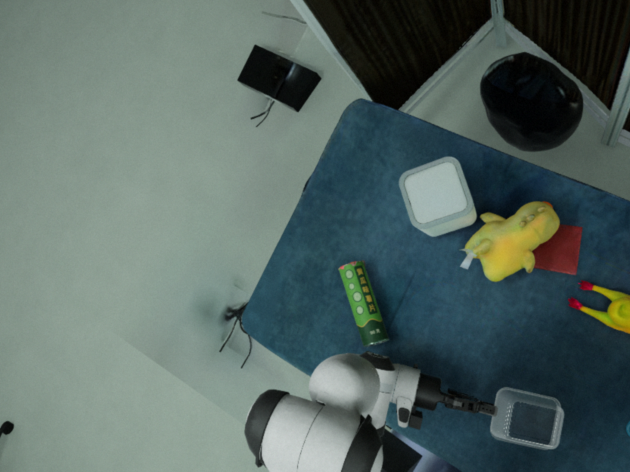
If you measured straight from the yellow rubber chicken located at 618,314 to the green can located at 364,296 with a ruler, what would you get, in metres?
0.55
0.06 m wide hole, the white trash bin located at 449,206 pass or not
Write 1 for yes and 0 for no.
0
